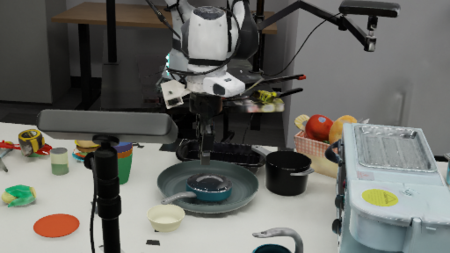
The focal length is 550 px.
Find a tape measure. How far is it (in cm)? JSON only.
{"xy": [28, 140], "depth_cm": 148.4}
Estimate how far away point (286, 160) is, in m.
1.454
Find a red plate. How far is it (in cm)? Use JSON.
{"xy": [50, 227], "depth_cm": 119.0}
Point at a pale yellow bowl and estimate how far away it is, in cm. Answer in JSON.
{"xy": [169, 214], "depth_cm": 124.0}
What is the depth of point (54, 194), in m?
1.337
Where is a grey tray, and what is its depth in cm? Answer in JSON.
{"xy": [371, 143], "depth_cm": 120.8}
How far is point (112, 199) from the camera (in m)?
0.709
